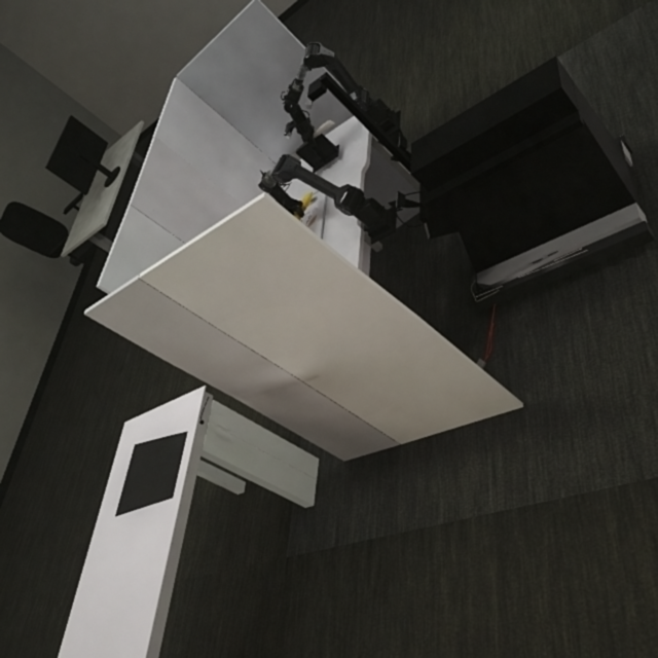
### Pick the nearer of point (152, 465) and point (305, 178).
Point (305, 178)

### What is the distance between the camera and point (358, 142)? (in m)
Approximately 3.16 m

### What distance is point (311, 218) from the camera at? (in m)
Approximately 3.09 m

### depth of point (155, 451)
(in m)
Approximately 3.04 m

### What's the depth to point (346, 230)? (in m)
Approximately 2.86 m

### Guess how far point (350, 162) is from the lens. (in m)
Approximately 3.12 m

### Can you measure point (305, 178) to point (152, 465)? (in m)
Approximately 1.38 m

